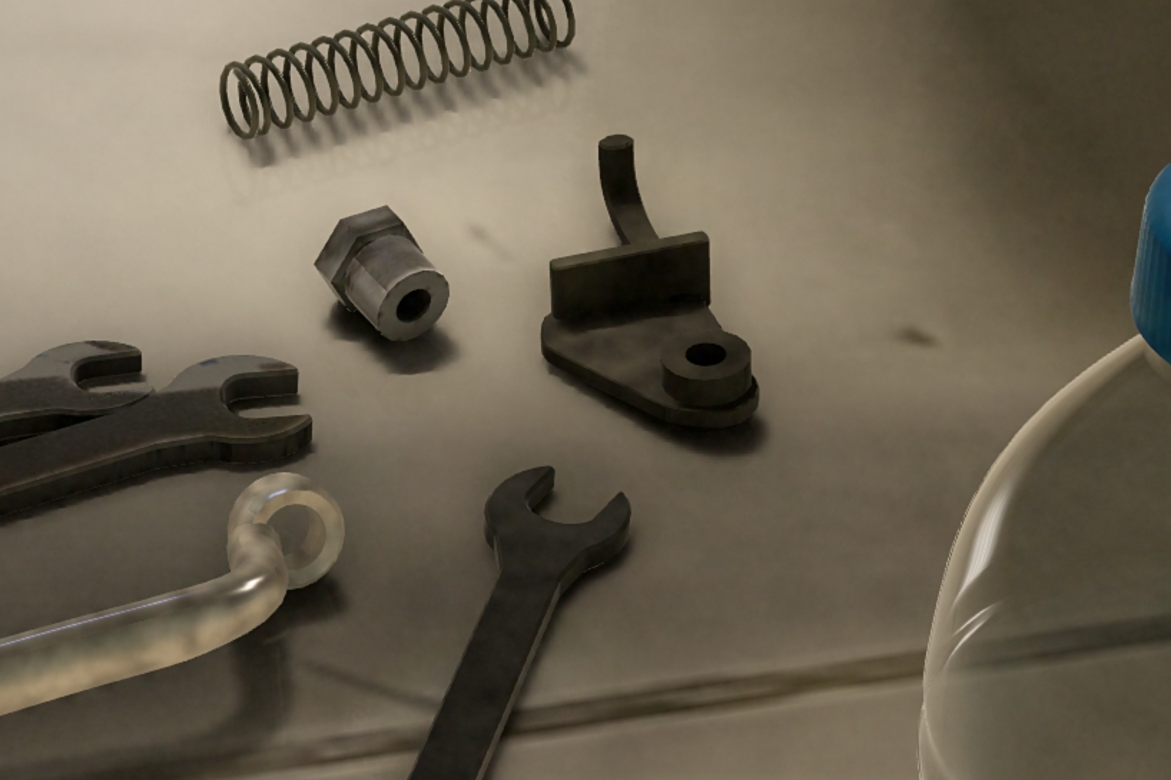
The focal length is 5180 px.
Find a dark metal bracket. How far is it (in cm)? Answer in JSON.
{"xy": [603, 318], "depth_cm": 75.5}
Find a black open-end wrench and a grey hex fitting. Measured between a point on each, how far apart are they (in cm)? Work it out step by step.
Black open-end wrench: at (518, 538), depth ~ 70.9 cm
Grey hex fitting: at (400, 281), depth ~ 74.7 cm
Offset in the image plane ~ 3.9 cm
Depth offset = 74.7 - 70.9 = 3.8 cm
Straight-line distance = sqrt(offset in the image plane**2 + depth offset**2) = sqrt(3.9**2 + 3.8**2) = 5.4 cm
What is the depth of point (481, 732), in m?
0.67
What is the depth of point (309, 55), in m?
0.81
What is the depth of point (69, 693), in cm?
66.8
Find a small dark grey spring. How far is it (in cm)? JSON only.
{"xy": [524, 10], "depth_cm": 81.6}
